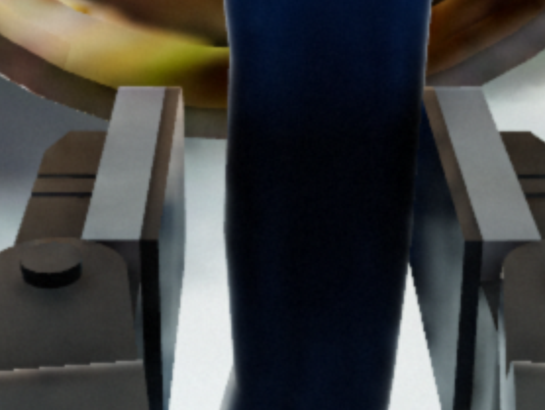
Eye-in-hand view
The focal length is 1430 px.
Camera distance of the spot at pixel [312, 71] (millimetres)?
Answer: 144
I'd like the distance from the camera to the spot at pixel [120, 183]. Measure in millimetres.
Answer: 132
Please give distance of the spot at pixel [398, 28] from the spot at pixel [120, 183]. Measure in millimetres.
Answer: 32
